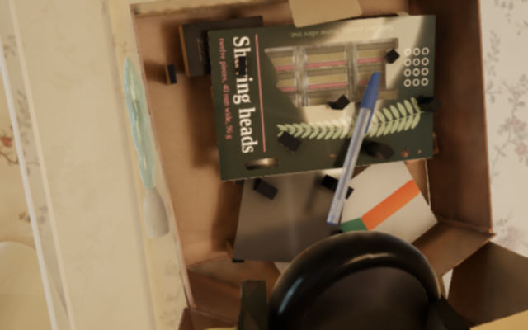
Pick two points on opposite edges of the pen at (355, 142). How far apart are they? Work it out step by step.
True span: about 14.0 cm
Edge pixels: (331, 225), (377, 71)
Span in the image = sqrt((377 - 331)^2 + (225 - 71)^2) = 161 px
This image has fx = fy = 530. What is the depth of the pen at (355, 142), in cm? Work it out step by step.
Depth = focal length * true span / span in the image = 530 * 14.0 / 161 = 46.1 cm
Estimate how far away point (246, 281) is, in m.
0.156
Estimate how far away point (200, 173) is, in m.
0.517
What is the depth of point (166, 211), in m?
0.502
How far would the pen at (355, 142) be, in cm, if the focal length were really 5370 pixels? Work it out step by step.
Depth = focal length * true span / span in the image = 5370 * 14.0 / 161 = 467.0 cm
